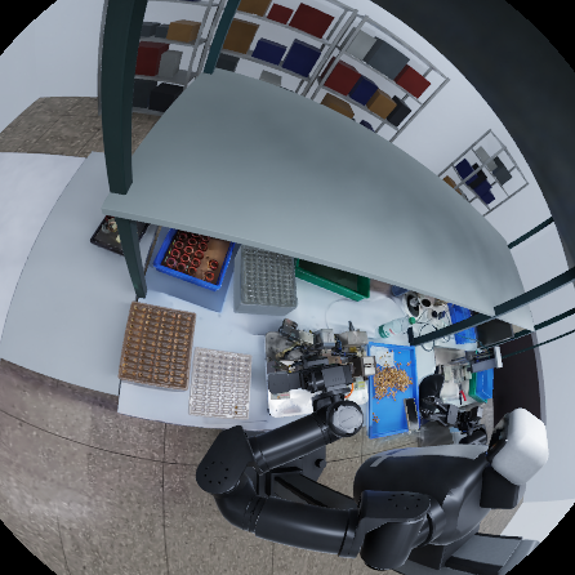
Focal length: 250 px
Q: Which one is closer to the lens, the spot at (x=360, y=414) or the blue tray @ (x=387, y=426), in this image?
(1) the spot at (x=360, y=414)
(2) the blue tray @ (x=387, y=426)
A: (1)
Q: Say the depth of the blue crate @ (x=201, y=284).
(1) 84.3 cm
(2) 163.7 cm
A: (1)
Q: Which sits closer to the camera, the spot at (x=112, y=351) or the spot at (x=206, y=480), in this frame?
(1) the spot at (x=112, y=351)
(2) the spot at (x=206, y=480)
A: (2)
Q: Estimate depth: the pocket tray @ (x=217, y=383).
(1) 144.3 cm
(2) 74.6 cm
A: (2)
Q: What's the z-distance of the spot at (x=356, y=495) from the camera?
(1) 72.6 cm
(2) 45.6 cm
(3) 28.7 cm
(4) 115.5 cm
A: (2)
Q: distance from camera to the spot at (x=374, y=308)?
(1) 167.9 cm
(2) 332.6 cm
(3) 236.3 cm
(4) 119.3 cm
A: (4)
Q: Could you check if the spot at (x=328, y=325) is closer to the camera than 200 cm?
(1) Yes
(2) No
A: (1)
